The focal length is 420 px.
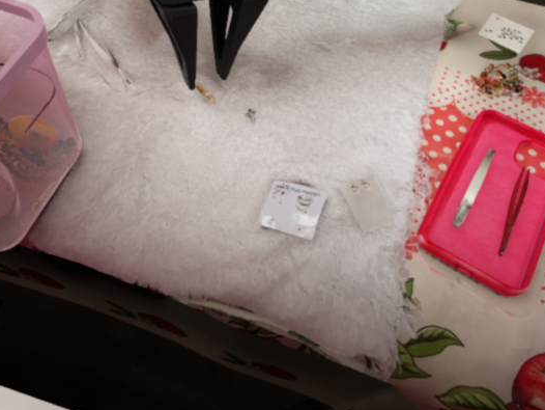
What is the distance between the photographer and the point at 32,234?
0.882ft

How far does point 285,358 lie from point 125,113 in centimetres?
22.4

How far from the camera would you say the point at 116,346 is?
2.998 ft

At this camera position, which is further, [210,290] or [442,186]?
[442,186]

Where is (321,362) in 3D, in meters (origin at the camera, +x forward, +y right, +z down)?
(0.267, 0.031, 0.102)

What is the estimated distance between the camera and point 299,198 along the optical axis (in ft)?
0.97

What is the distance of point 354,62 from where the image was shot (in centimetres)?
39.2

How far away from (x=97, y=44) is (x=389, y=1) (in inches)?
11.28

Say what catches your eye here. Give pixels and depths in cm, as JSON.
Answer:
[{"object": "white rectangular card", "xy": [489, 26], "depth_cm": 44.2}, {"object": "long silver tweezers", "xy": [108, 59], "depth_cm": 34.7}, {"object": "white earring card", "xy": [364, 209], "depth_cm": 30.2}, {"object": "tangled beaded chain", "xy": [515, 90], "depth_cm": 39.2}, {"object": "square earring card", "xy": [293, 212], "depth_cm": 29.6}, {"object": "pink phone case", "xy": [486, 131], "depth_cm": 36.8}]

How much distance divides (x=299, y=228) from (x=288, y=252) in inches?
0.78

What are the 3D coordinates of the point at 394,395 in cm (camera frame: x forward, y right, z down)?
(26.3, 7.6, 12.0)

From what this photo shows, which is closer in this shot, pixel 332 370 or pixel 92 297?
pixel 332 370

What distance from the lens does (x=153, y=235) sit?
280 millimetres

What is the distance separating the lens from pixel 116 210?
283 millimetres

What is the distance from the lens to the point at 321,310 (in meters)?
0.27

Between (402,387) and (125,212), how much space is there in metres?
0.21

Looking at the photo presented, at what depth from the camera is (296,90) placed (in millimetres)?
367

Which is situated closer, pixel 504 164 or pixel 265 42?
pixel 504 164
